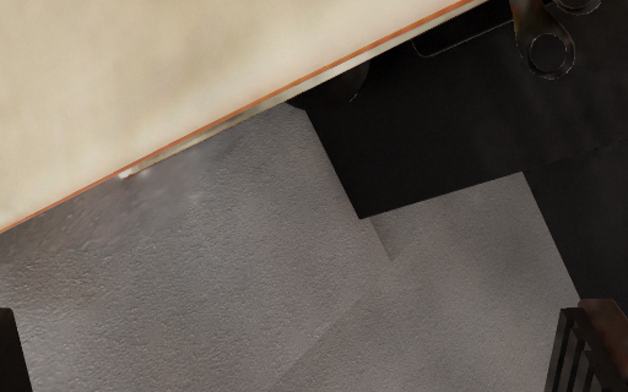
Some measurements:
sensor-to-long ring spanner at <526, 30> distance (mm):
451
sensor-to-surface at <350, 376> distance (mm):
970
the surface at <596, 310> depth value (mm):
92
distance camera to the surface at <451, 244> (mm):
1237
